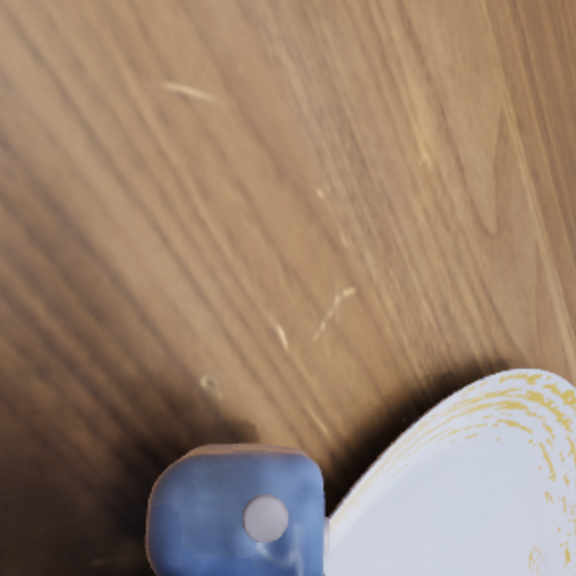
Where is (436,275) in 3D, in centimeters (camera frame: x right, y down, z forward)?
(4.4, -0.4, 25.0)

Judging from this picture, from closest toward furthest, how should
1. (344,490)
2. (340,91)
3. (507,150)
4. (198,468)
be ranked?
(198,468)
(340,91)
(344,490)
(507,150)

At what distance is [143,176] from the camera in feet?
0.535

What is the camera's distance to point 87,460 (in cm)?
16.5

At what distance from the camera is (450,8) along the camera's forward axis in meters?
0.231

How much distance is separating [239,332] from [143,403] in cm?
2.9

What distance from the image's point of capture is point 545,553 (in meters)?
0.345

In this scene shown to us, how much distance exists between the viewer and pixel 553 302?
314 millimetres

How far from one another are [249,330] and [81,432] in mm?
47

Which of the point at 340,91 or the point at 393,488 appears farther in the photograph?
the point at 393,488

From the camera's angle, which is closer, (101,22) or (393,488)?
(101,22)

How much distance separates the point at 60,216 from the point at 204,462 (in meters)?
0.051

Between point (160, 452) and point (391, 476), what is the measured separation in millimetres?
83

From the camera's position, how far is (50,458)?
6.25 inches

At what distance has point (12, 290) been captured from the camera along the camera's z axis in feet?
0.481

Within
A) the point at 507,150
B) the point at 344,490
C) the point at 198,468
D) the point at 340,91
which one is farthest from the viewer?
the point at 507,150

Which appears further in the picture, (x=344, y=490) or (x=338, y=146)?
(x=344, y=490)

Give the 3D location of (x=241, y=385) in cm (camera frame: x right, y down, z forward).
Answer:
(-1.1, 2.3, 19.5)

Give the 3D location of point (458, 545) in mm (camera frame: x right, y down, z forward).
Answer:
(58, 87, 286)

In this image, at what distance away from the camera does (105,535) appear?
0.172m

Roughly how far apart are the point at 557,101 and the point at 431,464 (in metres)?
0.131

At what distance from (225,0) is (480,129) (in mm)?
109

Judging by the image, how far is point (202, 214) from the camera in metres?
0.176
